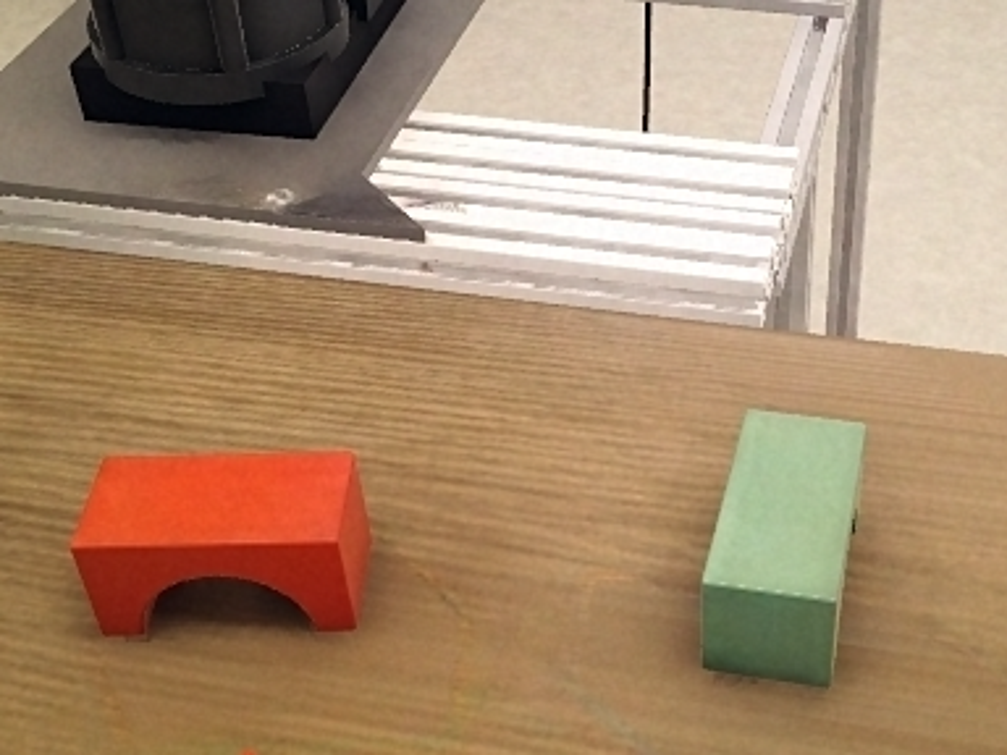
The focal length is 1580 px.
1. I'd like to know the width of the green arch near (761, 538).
3.0 centimeters
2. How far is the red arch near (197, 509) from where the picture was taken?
36.5 centimeters
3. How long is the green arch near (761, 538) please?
6.5 centimeters
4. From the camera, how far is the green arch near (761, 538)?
35.6 centimeters
